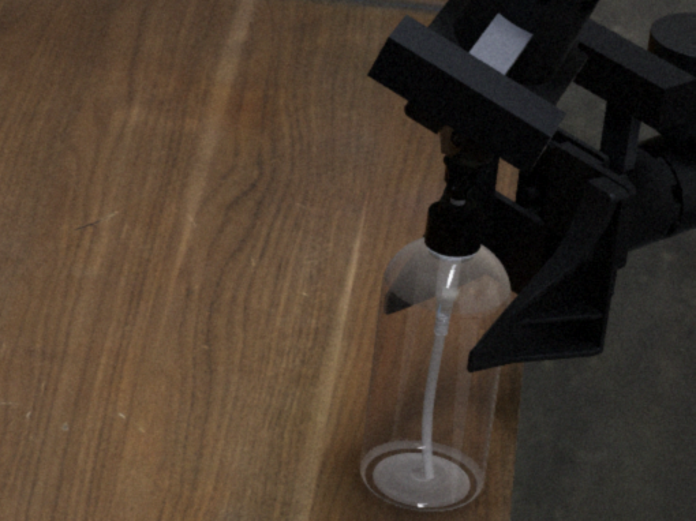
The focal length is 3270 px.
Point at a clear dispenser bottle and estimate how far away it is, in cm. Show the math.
Location: (404, 416)
Endpoints: (371, 368), (497, 383)
Apparent size = sqrt((497 - 371)^2 + (383 - 368)^2) = 127 px
Physical size: about 6.9 cm
Depth = focal length * physical size / apparent size = 3270 * 6.9 / 127 = 177.7 cm
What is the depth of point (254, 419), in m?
1.874
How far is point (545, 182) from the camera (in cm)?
181.8
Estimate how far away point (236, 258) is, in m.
2.033
